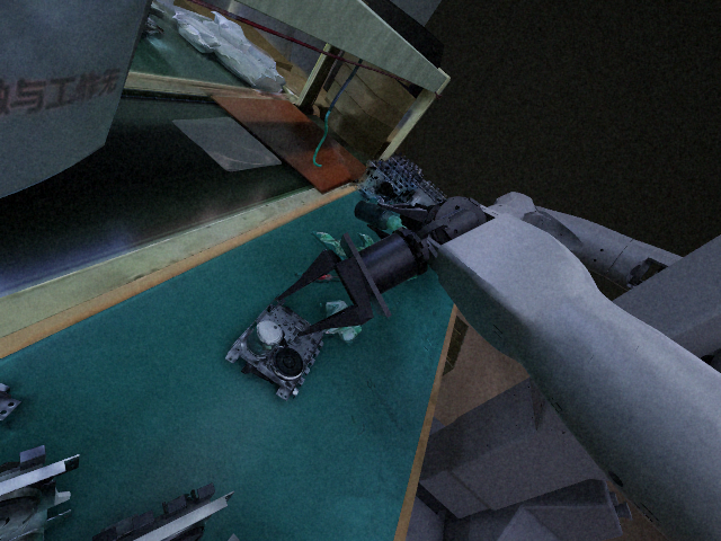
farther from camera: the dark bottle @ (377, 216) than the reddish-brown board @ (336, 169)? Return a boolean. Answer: False
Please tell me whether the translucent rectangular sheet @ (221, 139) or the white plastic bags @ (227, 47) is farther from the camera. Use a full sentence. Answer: Comparing the translucent rectangular sheet @ (221, 139) with the white plastic bags @ (227, 47), the object at greater depth is the white plastic bags.
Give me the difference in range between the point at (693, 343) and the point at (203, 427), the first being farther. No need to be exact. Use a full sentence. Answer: The extra depth of the point at (693, 343) over the point at (203, 427) is 23cm.
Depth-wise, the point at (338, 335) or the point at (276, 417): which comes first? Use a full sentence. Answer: Looking at the point at (338, 335) and the point at (276, 417), the camera sits closer to the point at (276, 417).
